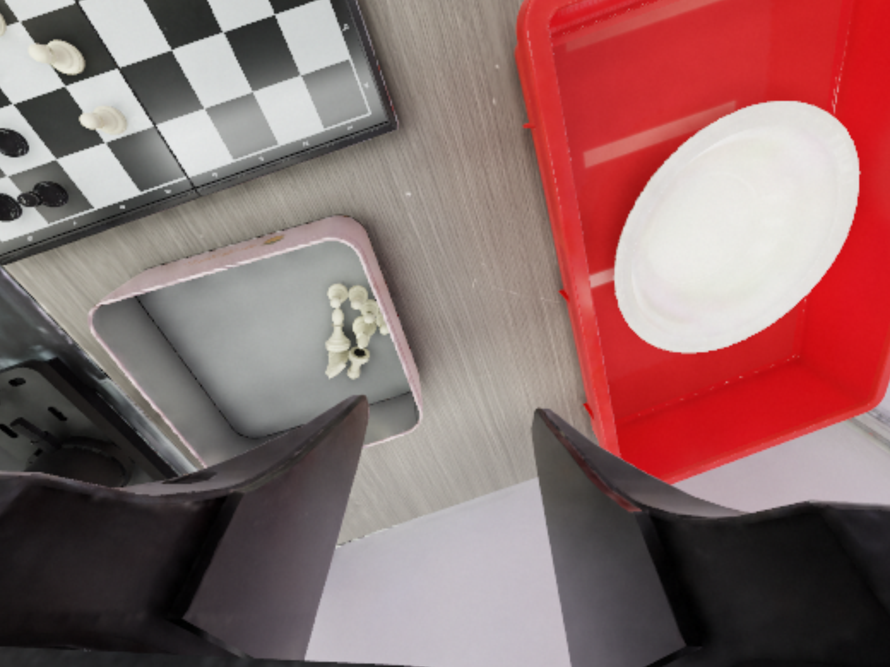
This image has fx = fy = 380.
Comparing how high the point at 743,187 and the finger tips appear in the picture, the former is higher.
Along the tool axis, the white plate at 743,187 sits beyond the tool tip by 10 in.
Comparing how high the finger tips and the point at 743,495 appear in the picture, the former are higher.
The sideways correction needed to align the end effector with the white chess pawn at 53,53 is 9 in to the left.
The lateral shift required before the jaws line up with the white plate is 10 in to the right.
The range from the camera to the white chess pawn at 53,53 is 8 in.
